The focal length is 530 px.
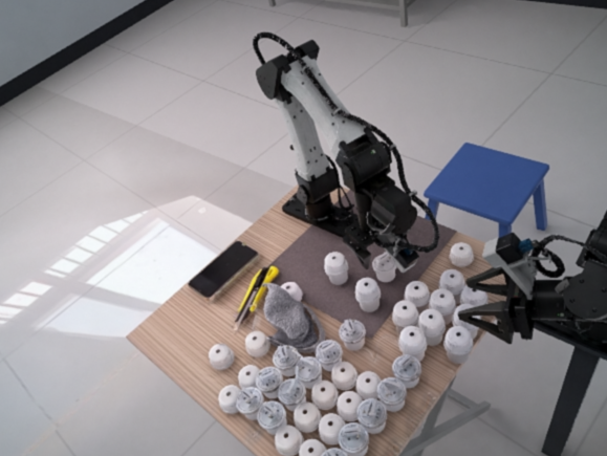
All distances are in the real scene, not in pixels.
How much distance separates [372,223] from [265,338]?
0.308 metres

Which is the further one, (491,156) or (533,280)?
(491,156)

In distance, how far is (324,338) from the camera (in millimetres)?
1043

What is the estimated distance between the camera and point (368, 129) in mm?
915

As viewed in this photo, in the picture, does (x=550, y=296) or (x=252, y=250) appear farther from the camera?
(x=252, y=250)

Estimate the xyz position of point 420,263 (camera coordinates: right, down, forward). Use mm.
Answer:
(248, 75, 1128)

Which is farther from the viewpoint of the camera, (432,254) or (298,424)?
(432,254)

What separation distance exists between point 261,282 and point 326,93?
0.445 m

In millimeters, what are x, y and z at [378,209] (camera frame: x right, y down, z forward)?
(130, -33, 922)

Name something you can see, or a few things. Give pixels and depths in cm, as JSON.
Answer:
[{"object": "gray knitted cloth", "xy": [298, 323], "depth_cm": 103.4}, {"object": "low stool", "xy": [504, 174], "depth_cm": 162.4}, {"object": "black smartphone", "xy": [240, 258], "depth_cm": 122.2}]

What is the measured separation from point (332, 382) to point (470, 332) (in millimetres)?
263

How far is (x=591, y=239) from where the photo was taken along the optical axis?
2.368 ft

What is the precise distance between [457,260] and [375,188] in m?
0.292

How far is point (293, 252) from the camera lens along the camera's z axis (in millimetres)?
1222

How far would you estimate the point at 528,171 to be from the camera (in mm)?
1614

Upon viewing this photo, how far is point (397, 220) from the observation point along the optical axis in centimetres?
90.3

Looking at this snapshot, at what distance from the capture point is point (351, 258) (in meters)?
1.175

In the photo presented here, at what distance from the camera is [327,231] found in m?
1.240
